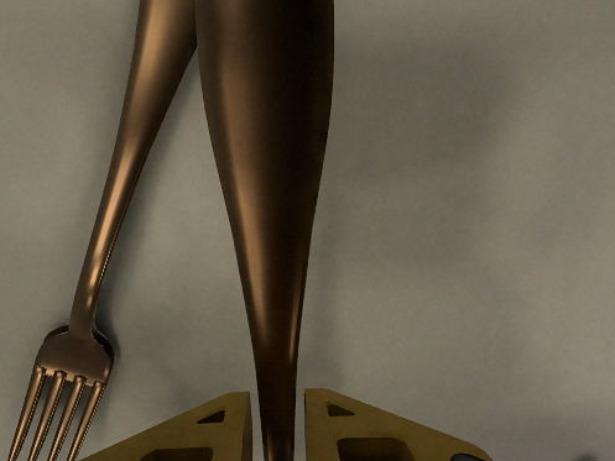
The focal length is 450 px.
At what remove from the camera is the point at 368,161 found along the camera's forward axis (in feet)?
0.425

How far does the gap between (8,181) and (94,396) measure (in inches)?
3.32

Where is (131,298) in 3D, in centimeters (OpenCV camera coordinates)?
(-6.1, 2.3, 15.0)

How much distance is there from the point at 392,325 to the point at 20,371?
0.142 metres

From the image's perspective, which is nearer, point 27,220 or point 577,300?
point 27,220

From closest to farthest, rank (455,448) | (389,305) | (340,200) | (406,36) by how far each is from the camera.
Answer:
(455,448) < (406,36) < (340,200) < (389,305)

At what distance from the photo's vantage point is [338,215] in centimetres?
13.8

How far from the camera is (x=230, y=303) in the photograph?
0.154 m

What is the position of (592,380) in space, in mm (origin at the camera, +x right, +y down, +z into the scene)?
(115, 61, 186)

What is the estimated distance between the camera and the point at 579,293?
0.161 meters

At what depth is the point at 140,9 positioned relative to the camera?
0.100 metres

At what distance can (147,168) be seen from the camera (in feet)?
0.414

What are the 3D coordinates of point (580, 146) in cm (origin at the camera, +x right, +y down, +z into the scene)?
(7.8, -2.4, 13.1)

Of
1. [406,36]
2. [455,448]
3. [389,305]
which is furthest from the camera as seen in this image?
[389,305]

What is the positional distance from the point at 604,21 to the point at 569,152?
34 mm

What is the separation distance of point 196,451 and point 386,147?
0.303 ft

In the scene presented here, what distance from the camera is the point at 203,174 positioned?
0.128 meters

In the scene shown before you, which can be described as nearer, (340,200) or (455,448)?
(455,448)

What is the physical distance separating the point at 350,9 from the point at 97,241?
0.088 m

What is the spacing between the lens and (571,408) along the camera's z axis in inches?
7.67

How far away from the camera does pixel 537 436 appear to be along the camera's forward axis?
0.671 feet

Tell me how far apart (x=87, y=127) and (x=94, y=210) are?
0.026 meters

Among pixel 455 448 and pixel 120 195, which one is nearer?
pixel 455 448
